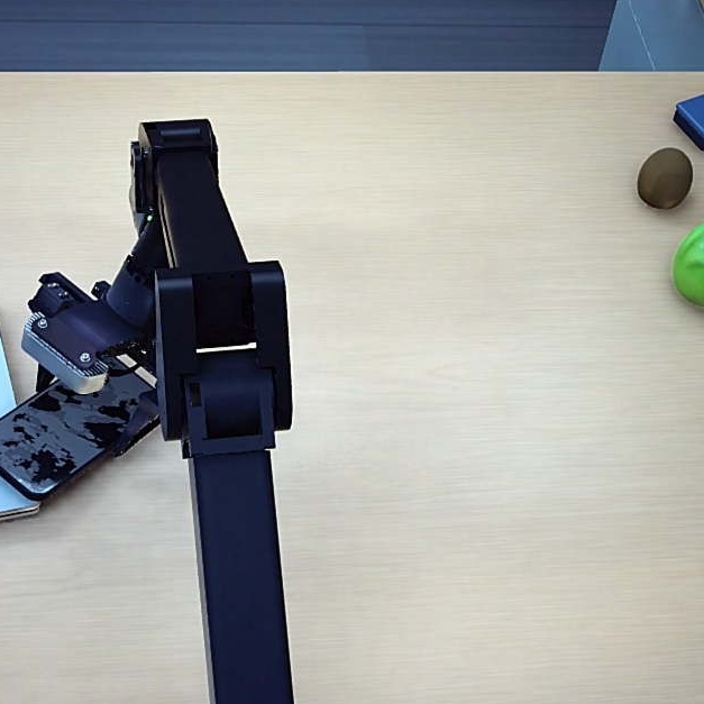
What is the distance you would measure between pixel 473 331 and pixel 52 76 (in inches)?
20.39

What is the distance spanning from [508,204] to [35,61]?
141.5cm

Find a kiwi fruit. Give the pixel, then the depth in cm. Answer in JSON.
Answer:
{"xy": [663, 176], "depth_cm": 168.6}

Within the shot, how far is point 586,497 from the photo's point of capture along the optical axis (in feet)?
4.833

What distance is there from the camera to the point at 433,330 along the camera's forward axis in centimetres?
158.1

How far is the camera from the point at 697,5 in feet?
7.295

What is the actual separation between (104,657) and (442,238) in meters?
0.553

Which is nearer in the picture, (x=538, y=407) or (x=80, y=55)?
(x=538, y=407)

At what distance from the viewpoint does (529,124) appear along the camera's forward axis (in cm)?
178.0

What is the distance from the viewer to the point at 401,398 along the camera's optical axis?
1.525 m

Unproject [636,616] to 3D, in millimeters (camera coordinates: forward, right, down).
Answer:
(1399, 231, 215)

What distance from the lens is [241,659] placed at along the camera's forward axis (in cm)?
112.7

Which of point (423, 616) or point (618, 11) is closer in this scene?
point (423, 616)

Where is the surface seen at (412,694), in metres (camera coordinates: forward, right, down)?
(1.332, 0.047, 0.265)

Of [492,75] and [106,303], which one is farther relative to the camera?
[492,75]

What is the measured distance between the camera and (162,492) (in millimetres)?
1433

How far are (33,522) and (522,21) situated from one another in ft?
6.319

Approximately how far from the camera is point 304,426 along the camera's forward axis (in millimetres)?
1493
